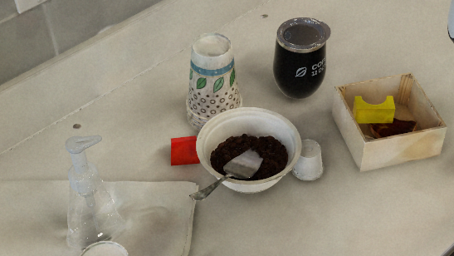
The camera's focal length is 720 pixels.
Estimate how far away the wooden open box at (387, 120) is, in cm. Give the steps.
True size ≈ 15.4 cm
Opposite edges: (339, 130), (437, 110)
Size in pixels = √((437 - 339)² + (130 - 110)²) = 100 px
Depth = focal length × true size / size in pixels = 720 × 15.4 / 100 = 110.9 cm
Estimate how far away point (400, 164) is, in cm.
112.0
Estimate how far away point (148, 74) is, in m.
1.258
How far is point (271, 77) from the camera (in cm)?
125.4
